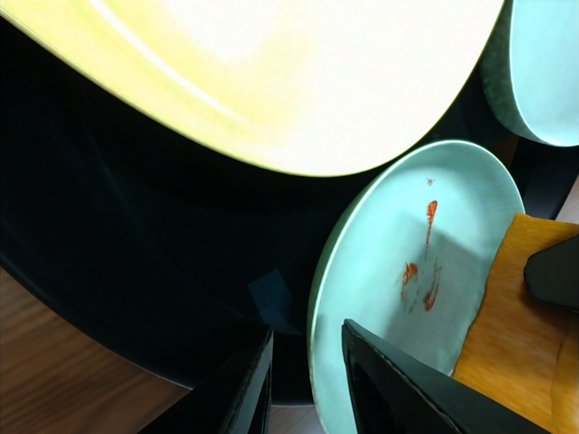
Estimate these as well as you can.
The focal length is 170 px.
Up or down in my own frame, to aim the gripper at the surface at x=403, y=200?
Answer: up
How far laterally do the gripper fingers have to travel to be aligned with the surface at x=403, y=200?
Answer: right by 6.4 cm
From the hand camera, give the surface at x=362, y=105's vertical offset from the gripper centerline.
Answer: up by 10.0 cm
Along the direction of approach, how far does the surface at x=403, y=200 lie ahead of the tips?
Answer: 4.2 cm
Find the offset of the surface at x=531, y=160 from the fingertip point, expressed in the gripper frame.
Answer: right by 21.8 cm, up by 9.1 cm, forward by 9.9 cm
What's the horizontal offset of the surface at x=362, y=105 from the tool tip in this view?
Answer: right by 2.8 cm
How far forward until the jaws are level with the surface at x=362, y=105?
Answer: 2.2 cm
